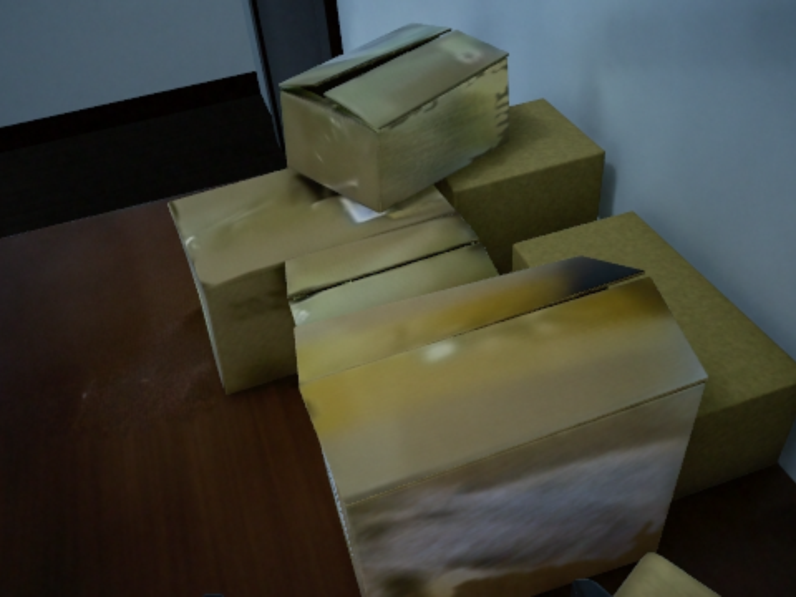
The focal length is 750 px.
Input: Which is more near to the fingers, the spot at pixel (589, 330) or the small open brown box located at (380, 151)?
Output: The spot at pixel (589, 330) is the nearer one.
Input: Where is the spot at pixel (556, 589) left-right relative to the gripper fingers, and how far?
Output: 80 mm right, more or less.
Input: How much approach distance remains between the fingertips and the spot at pixel (261, 209)?
Output: That'd be 366 mm.
Input: does the tool need to go right to center on the spot at pixel (261, 209)
Output: No
